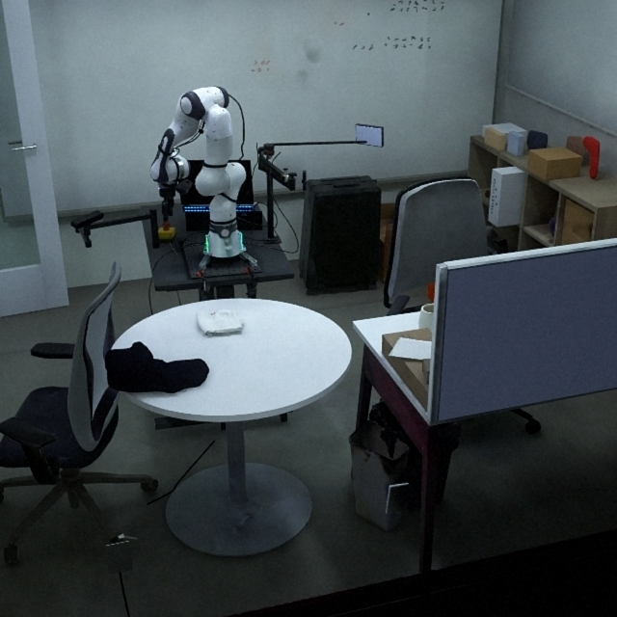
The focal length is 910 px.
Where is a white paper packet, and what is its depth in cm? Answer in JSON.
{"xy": [412, 351], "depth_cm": 320.0}
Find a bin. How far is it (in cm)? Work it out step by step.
Pixel: (375, 488)
Opposite edges: (378, 424), (378, 526)
Span in the image = 526 - 424 = 102 px
Real span ≈ 40.9 cm
Depth = focal length * real span / span in the image = 910 * 40.9 / 102 = 364.9 cm
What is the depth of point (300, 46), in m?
5.504
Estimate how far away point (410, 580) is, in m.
3.241
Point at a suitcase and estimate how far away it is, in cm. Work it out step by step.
Pixel: (342, 203)
Opposite edges: (337, 288), (341, 176)
Span in the image = sqrt((341 - 337)^2 + (288 - 176)^2) = 112 px
Real span ≈ 69.4 cm
Depth = focal length * real span / span in the image = 910 * 69.4 / 112 = 563.9 cm
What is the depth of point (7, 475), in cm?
395.1
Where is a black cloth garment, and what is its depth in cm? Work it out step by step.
Pixel: (131, 372)
Opposite edges: (105, 366), (209, 368)
Span in the image = sqrt((209 - 105)^2 + (368 - 366)^2) = 104 px
Real span ≈ 36.6 cm
Depth = focal length * real span / span in the image = 910 * 36.6 / 104 = 320.2 cm
